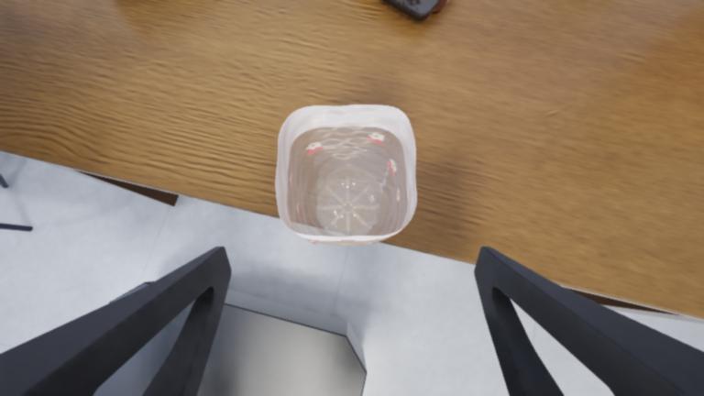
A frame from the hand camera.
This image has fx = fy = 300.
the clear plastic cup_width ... 7 centimetres
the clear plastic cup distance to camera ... 24 centimetres
